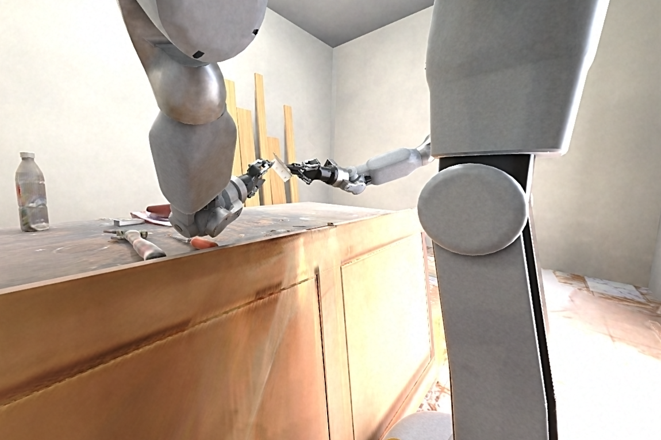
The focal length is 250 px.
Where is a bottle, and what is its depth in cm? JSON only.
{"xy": [32, 200], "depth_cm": 70.6}
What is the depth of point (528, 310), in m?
0.362
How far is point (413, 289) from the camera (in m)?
1.053
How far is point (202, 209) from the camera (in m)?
0.434
